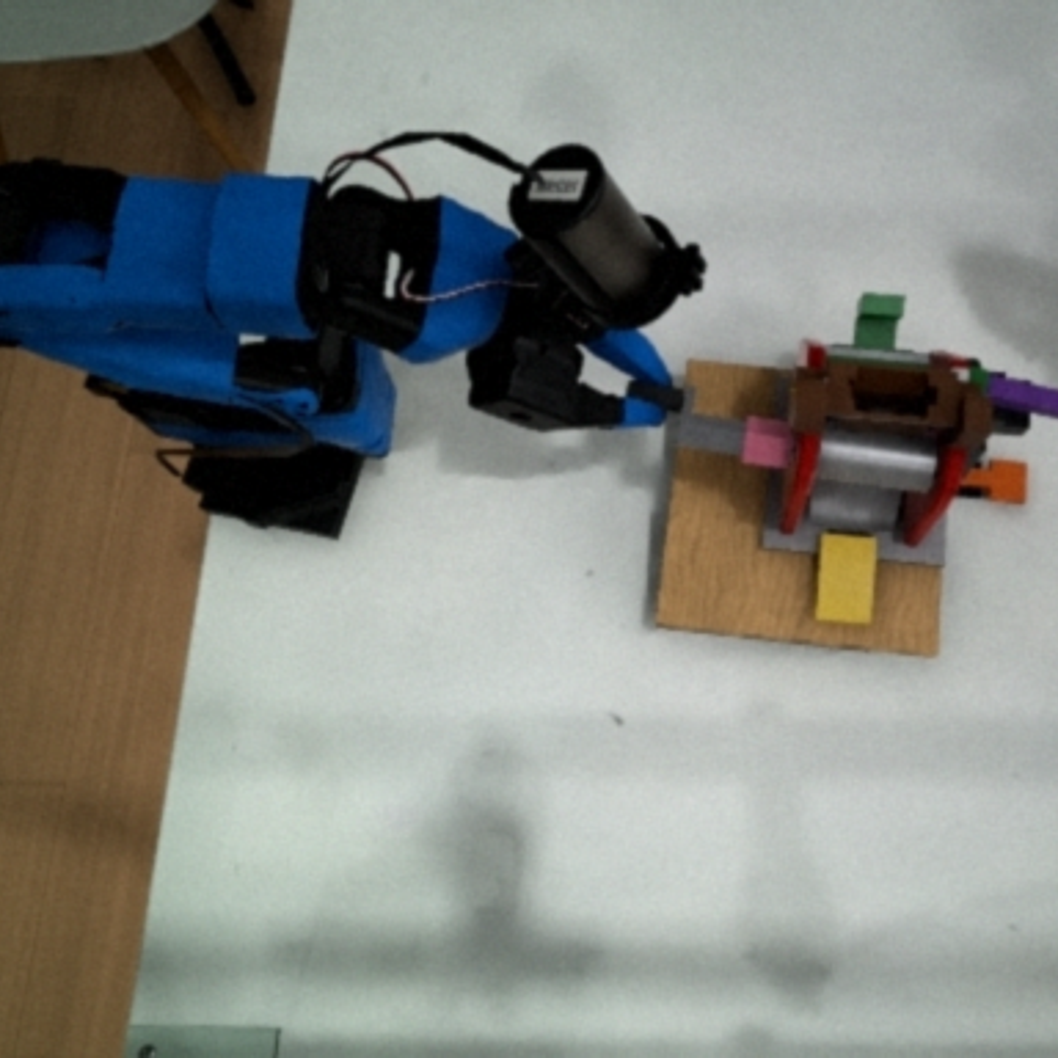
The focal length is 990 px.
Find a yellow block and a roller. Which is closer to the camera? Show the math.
Yellow block: at (844, 579), depth ≈ 49.8 cm
Roller: at (891, 453), depth ≈ 44.2 cm
Depths: 44.2 < 49.8
Answer: roller
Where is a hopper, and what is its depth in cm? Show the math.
Position in the image: (894, 389)
Endpoints: (793, 394), (991, 413)
Size in pixels = √((991 − 793)² + (413 − 394)²) = 199 px
True size ≈ 8.2 cm
Distance = focal length × true size ÷ size in pixels = 990 × 8.2 ÷ 199 = 40.8 cm
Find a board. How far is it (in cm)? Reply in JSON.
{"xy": [781, 602], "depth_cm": 50.5}
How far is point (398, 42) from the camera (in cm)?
64.8
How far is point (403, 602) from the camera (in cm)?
53.6
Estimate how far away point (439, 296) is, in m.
0.372
